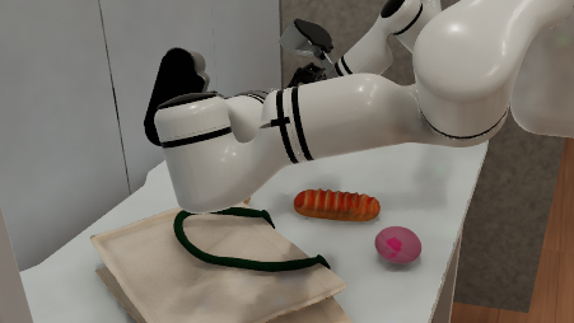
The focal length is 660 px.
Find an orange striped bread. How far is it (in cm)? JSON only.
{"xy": [335, 202], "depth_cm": 110.0}
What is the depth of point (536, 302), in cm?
220.3
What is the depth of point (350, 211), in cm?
109.3
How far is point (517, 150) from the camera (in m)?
1.88
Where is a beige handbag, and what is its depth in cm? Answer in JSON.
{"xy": [241, 276], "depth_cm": 86.3}
